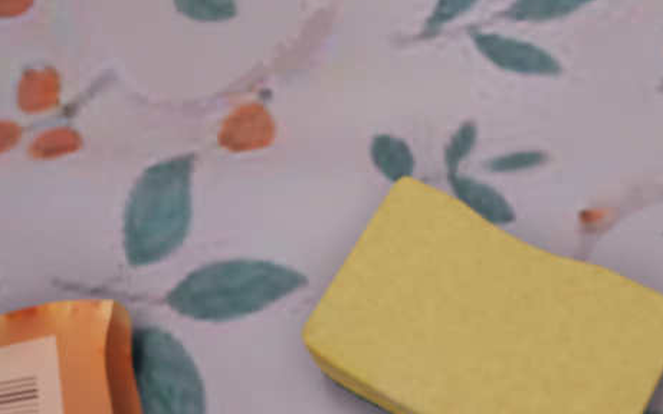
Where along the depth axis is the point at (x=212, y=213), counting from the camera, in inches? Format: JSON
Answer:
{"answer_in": 13.0}
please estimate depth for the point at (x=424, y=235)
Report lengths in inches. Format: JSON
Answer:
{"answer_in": 10.8}
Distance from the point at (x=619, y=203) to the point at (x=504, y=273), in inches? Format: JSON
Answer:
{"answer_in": 2.4}
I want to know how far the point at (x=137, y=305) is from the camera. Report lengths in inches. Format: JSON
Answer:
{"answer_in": 12.6}
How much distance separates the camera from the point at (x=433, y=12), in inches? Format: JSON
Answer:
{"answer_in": 13.7}
